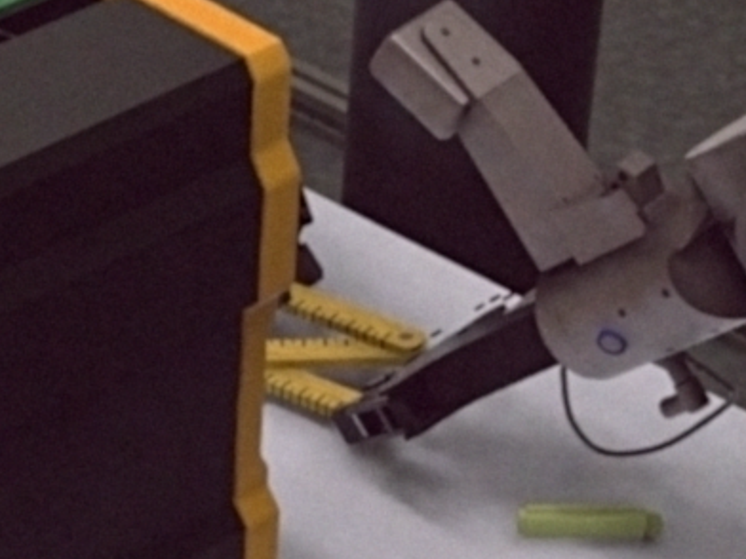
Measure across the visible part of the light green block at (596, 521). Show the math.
Real size ≈ 6.5 cm
Edge pixels: (518, 521), (663, 521)
Apparent size = 663 - 518 = 145 px
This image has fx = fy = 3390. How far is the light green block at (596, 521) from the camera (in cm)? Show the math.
Distance = focal length × real size / apparent size = 3390 × 6.5 / 145 = 152.0 cm
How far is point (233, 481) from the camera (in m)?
1.309
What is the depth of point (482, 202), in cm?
175.9
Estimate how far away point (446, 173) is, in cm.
175.1
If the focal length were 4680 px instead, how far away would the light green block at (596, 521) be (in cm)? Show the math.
Distance = focal length × real size / apparent size = 4680 × 6.5 / 145 = 209.8 cm
